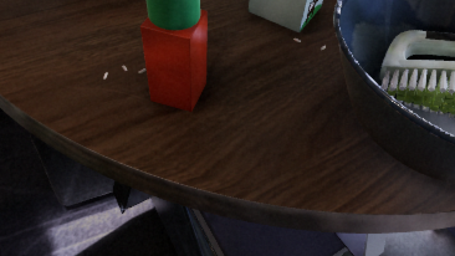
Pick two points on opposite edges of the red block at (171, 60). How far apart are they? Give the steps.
Real size: about 3.8 cm
Opposite edges: (145, 60), (206, 60)
Size in pixels = 206 - 145 = 61 px
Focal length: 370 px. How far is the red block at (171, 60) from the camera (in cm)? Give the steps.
Depth = focal length * real size / size in pixels = 370 * 3.8 / 61 = 23.0 cm
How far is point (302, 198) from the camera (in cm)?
21.1
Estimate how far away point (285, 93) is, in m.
0.266
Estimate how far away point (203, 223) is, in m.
0.654
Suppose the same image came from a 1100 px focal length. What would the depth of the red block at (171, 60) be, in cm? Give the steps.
Depth = focal length * real size / size in pixels = 1100 * 3.8 / 61 = 68.5 cm
